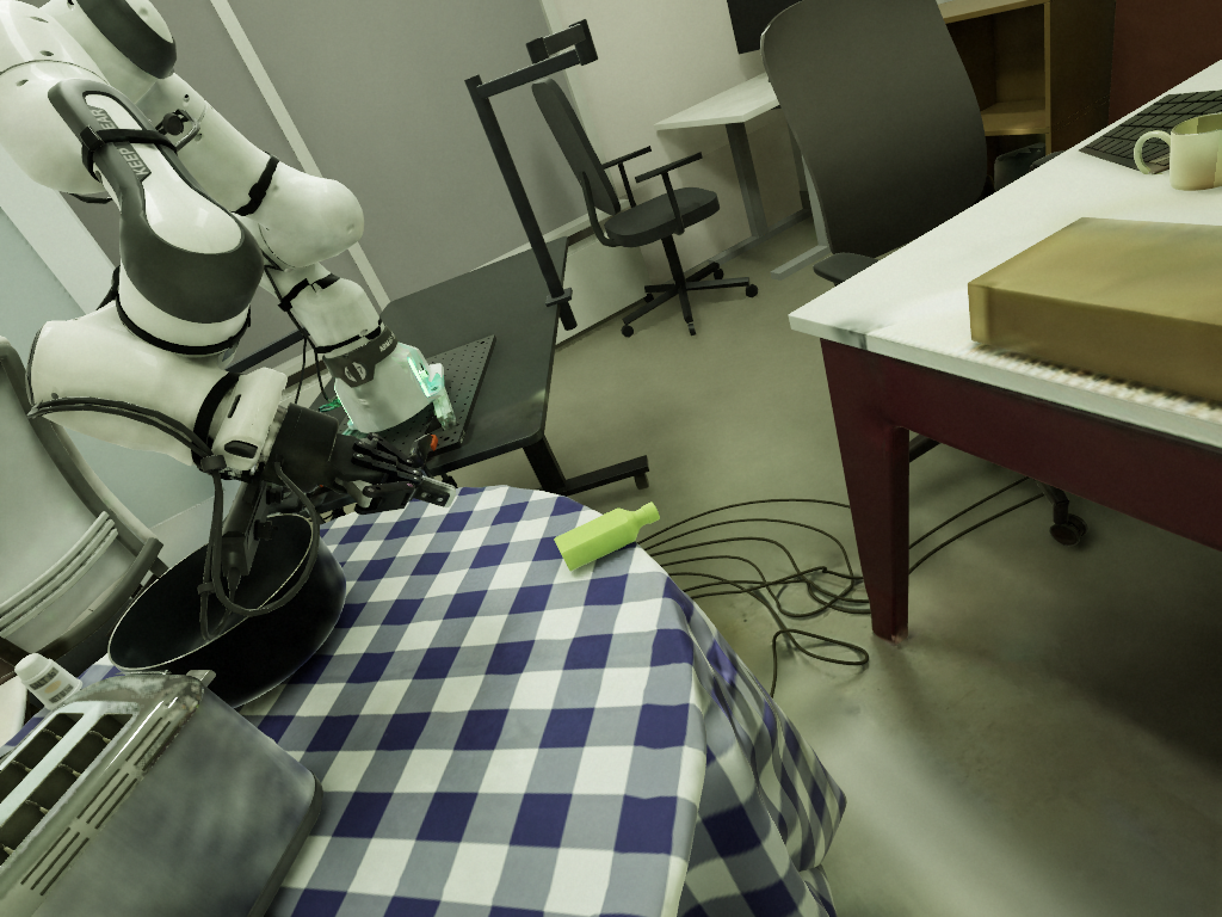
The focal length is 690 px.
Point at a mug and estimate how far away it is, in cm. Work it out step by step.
Position in the image: (1195, 166)
Edges: (1177, 125), (1177, 189)
Apparent span = 189 - 125 = 64 px
True span ~ 8.9 cm
Depth = focal length * true span / apparent span = 690 * 8.9 / 64 = 96.0 cm
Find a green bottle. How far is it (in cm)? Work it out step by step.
Position in the image: (600, 541)
Edges: (561, 555), (657, 509)
Apparent span = sqrt((657 - 561)**2 + (555 - 509)**2) = 106 px
True span ~ 11.8 cm
Depth = focal length * true span / apparent span = 690 * 11.8 / 106 = 76.8 cm
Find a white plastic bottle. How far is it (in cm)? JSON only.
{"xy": [59, 687], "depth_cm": 89.6}
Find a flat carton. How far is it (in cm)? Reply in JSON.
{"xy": [1133, 274], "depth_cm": 72.7}
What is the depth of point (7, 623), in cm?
132.9
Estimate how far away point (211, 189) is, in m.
0.935
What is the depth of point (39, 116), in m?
0.591
